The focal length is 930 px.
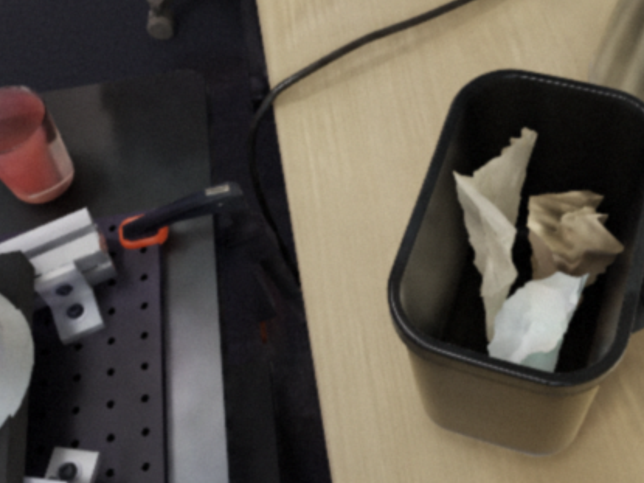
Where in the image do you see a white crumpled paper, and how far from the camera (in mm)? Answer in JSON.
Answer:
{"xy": [548, 317], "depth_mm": 512}

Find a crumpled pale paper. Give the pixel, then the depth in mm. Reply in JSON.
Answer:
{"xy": [506, 171], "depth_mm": 553}

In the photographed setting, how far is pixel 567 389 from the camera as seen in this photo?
459mm

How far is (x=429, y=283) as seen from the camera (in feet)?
1.860

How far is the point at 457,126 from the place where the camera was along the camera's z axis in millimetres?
546

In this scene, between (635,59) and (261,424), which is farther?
(261,424)

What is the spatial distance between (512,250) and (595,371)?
0.230 m

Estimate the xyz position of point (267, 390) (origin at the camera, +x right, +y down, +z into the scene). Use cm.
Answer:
(-8.3, 22.9, 145.2)

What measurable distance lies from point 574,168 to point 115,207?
393 millimetres

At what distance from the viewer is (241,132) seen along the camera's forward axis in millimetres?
1801

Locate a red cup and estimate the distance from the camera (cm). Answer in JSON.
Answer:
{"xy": [8, 131], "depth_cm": 80.0}

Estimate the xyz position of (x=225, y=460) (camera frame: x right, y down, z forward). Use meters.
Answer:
(-0.068, 0.156, 0.675)

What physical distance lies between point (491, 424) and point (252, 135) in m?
0.345

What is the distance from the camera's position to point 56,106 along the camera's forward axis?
86.4cm

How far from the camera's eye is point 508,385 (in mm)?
475

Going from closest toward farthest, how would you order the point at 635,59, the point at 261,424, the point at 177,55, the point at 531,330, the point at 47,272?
the point at 531,330
the point at 635,59
the point at 47,272
the point at 261,424
the point at 177,55

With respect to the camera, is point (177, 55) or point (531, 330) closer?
point (531, 330)

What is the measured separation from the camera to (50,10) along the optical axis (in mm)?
2034

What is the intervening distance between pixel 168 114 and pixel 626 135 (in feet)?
1.431

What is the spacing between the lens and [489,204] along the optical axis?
0.513 m

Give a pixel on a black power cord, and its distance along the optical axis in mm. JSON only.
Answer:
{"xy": [449, 5], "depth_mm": 781}
